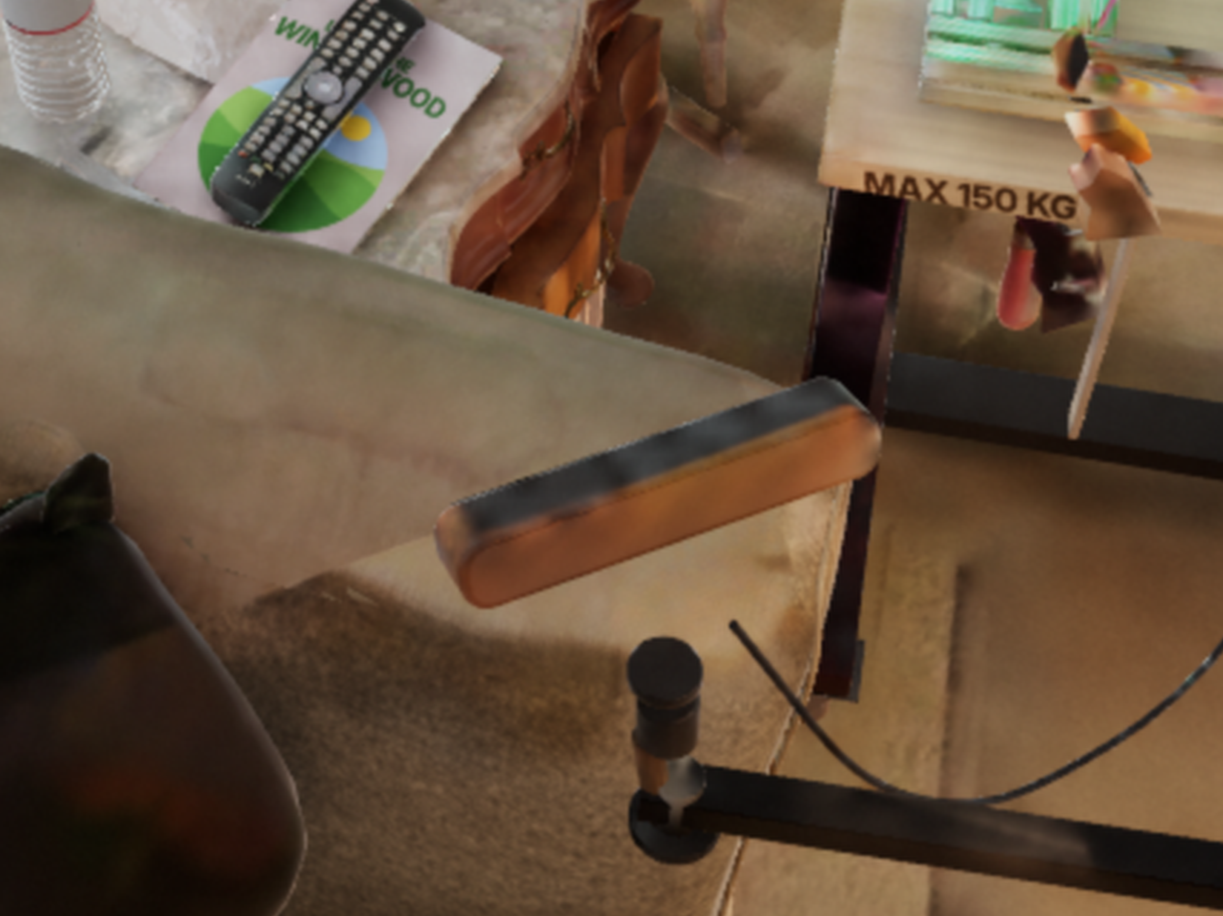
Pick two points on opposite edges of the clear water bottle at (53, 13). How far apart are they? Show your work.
True size ≈ 6.4 cm
Endpoints: (3, 25), (97, 4)
Size in pixels = √((97 - 3)² + (25 - 4)²) = 96 px
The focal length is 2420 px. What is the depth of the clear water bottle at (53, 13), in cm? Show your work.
Depth = focal length · true size / size in pixels = 2420 · 6.4 / 96 = 161.3 cm
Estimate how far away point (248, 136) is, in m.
1.611
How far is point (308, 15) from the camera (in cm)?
170.0
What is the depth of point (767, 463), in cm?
90.8
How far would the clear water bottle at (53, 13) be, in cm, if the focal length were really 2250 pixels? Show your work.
Depth = focal length · true size / size in pixels = 2250 · 6.4 / 96 = 150.0 cm
